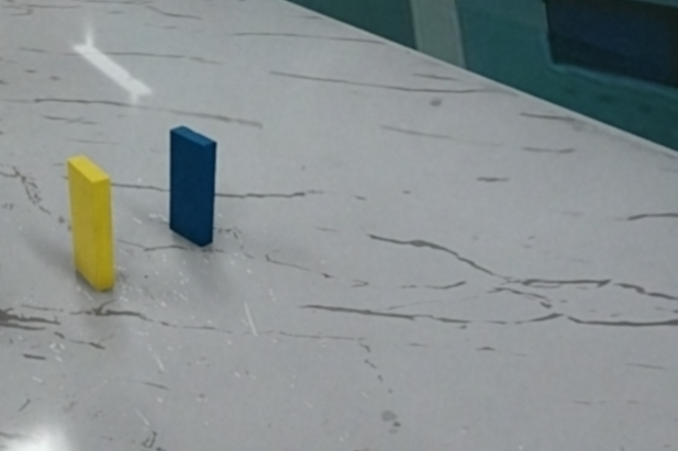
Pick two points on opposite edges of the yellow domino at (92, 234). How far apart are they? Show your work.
Physical size ≈ 4.6 cm
Edges: (87, 159), (97, 289)
Apparent size = √((97 − 87)² + (289 − 159)²) = 130 px
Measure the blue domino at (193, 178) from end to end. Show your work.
Physical size ≈ 4.4 cm
Edges: (193, 130), (193, 242)
Apparent size = 242 − 130 = 112 px
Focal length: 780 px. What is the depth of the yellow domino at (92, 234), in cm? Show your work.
Distance from the camera = focal length × physical size ÷ apparent size = 780 × 4.6 ÷ 130 = 27.6 cm
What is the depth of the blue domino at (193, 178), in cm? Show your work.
Distance from the camera = focal length × physical size ÷ apparent size = 780 × 4.4 ÷ 112 = 30.6 cm
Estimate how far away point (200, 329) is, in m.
0.27
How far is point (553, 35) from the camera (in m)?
0.70
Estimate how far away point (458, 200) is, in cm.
35.9
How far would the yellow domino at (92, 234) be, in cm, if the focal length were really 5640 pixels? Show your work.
Distance from the camera = focal length × physical size ÷ apparent size = 5640 × 4.6 ÷ 130 = 199.6 cm
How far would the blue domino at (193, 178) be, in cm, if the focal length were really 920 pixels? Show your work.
Distance from the camera = focal length × physical size ÷ apparent size = 920 × 4.4 ÷ 112 = 36.1 cm
